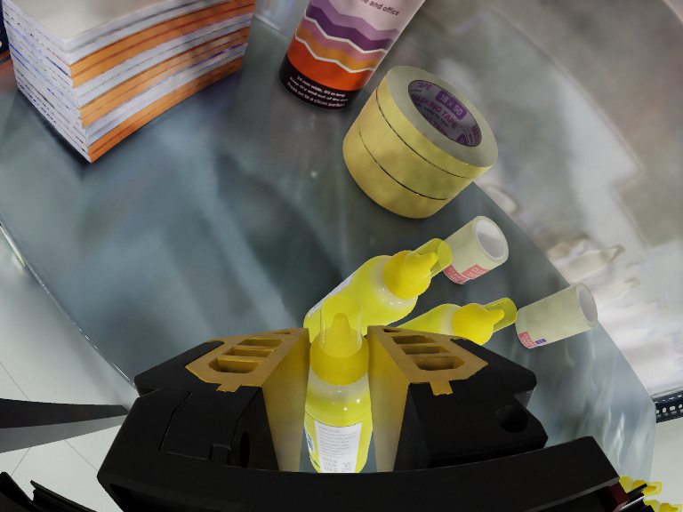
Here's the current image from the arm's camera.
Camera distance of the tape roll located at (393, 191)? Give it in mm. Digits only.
276
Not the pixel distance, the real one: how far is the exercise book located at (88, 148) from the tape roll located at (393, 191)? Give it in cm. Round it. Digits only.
24
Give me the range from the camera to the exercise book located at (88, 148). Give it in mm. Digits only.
185
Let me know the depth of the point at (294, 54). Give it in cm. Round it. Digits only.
28
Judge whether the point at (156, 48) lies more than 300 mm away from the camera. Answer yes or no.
no
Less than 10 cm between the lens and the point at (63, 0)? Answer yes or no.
no
